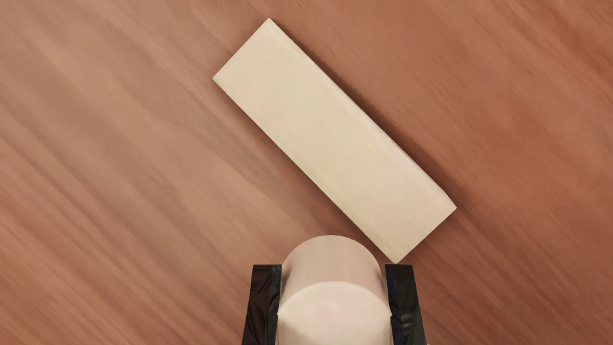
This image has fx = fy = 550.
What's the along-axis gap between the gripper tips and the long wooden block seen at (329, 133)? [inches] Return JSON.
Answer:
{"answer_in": 2.3}
